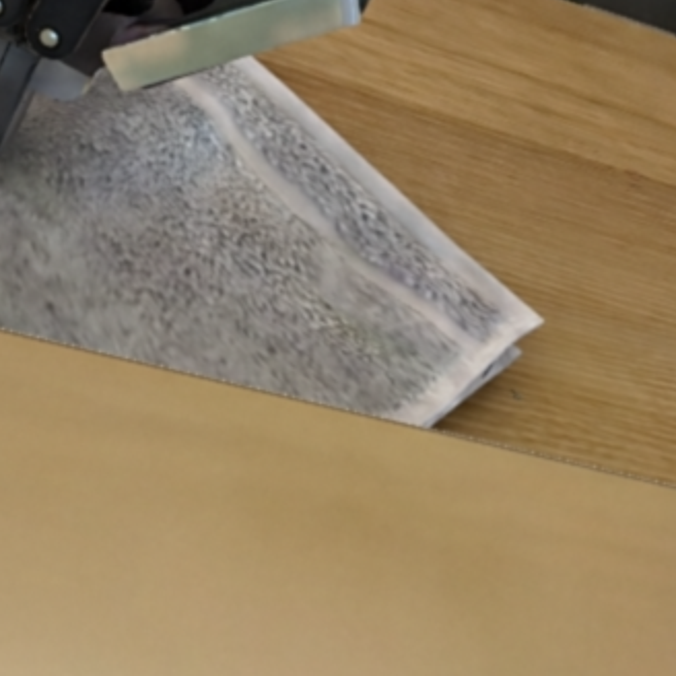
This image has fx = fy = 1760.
What is the Euclidean distance between the point at (664, 66) and the point at (330, 454) (cm)?
48 cm.
Find the real distance, not the image one, between the point at (73, 396) and the point at (268, 114). (Unit: cm)
28 cm.
Can you estimate how far the point at (190, 190) is from the point at (411, 586) (cm)?
24 cm.
Need depth of the point at (664, 66) from the camera. (Unit: cm)
67 cm.
Depth-wise, how much farther is the point at (392, 17) than the point at (73, 396) (cm)?
39 cm.
Find the depth of the point at (411, 586). (Unit: cm)
21 cm.
